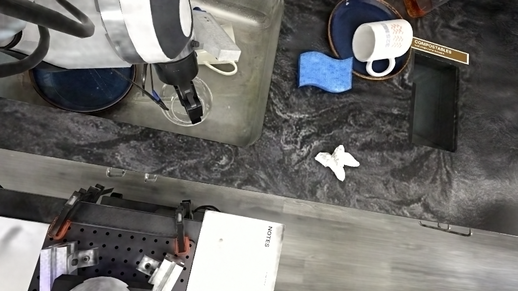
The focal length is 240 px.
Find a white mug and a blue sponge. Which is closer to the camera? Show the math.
White mug: at (373, 37), depth ≈ 58.4 cm
Blue sponge: at (322, 64), depth ≈ 52.4 cm
Depths: 52.4 < 58.4
Answer: blue sponge
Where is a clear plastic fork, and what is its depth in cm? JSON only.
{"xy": [98, 79], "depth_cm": 57.0}
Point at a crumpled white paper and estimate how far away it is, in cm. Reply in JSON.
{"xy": [342, 157], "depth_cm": 50.8}
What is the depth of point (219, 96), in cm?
65.5
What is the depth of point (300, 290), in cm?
135.9
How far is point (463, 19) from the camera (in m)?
0.681
